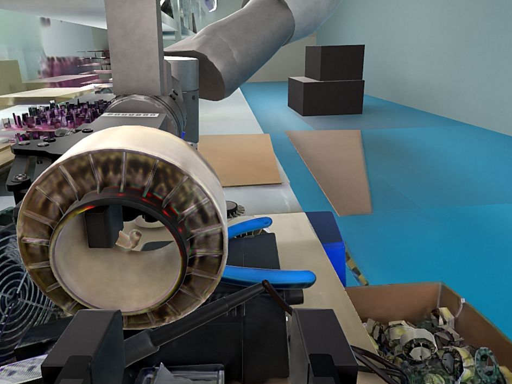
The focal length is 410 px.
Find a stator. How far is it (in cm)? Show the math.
Location: (121, 281)
Edge pixels: (50, 300), (209, 162)
Apparent size = √((209 - 50)² + (300 - 162)²) = 211 px
Actual size ≈ 7.2 cm
Distance from the camera = focal length × actual size / apparent size = 410 × 7.2 / 211 = 14.0 cm
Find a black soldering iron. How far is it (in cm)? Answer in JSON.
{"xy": [138, 342], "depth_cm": 28.2}
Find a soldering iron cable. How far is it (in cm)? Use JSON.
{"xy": [384, 376], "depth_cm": 30.5}
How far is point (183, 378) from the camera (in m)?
0.326
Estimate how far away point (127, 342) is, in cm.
28.5
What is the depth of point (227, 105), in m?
2.022
